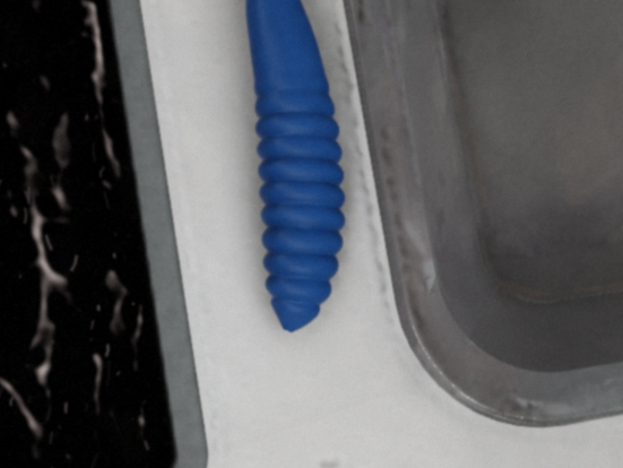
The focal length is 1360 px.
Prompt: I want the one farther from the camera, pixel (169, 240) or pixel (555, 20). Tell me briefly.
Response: Pixel (555, 20), by depth.

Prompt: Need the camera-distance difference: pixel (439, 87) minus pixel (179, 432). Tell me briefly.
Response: It's 0.061 metres deeper.

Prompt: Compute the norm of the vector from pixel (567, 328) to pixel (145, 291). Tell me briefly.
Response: ~0.119 metres

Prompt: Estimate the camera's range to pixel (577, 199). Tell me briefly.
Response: It's roughly 0.403 metres from the lens.

